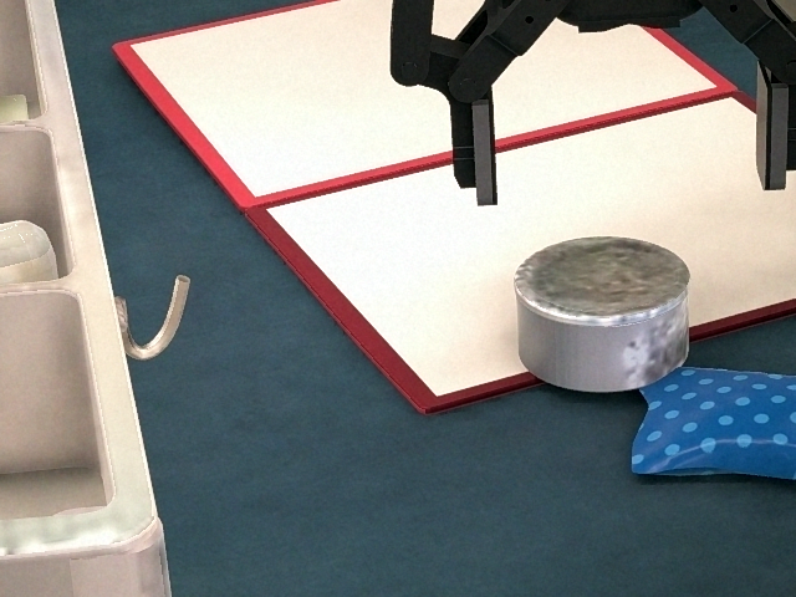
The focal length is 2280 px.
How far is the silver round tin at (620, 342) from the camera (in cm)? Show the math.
Physical size ≈ 5.6 cm
Endpoints: (518, 344), (688, 342)
Size in pixels = √((688 - 518)² + (344 - 342)²) = 170 px
Depth = focal length · physical size / size in pixels = 2280 · 5.6 / 170 = 75.1 cm
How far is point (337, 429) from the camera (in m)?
0.741
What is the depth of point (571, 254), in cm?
77.1
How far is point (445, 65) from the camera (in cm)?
70.9
